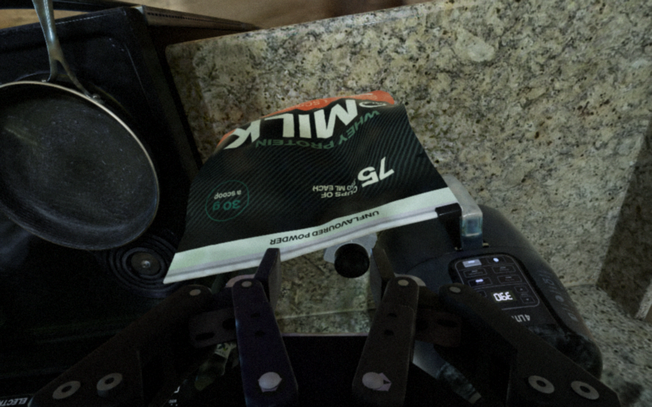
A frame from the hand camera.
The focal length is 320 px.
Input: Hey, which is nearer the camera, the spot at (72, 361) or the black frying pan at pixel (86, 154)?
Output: The black frying pan at pixel (86, 154)
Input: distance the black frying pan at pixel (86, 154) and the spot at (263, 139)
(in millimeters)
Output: 325 mm
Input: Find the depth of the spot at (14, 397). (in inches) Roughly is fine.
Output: 22 in
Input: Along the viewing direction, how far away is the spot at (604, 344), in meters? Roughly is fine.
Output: 0.60 m
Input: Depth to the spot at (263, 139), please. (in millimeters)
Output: 397 mm
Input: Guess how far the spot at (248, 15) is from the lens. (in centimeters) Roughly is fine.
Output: 127 cm
